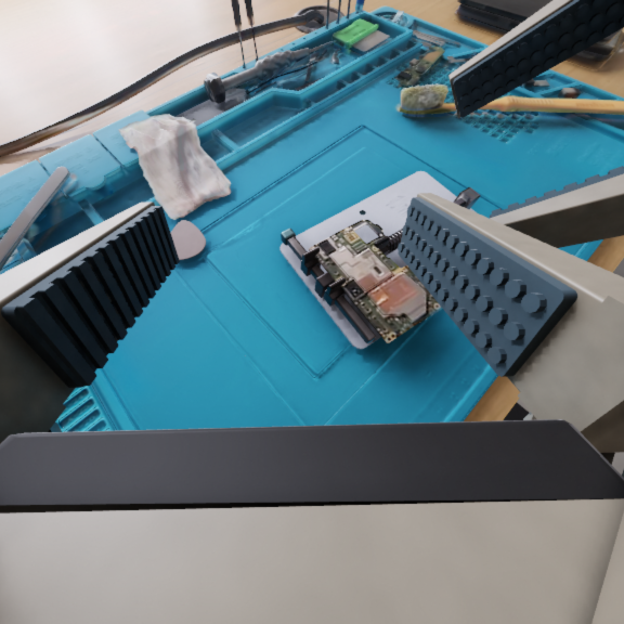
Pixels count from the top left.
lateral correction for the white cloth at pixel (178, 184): Left
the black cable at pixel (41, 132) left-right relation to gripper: Left
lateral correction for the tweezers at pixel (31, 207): Left
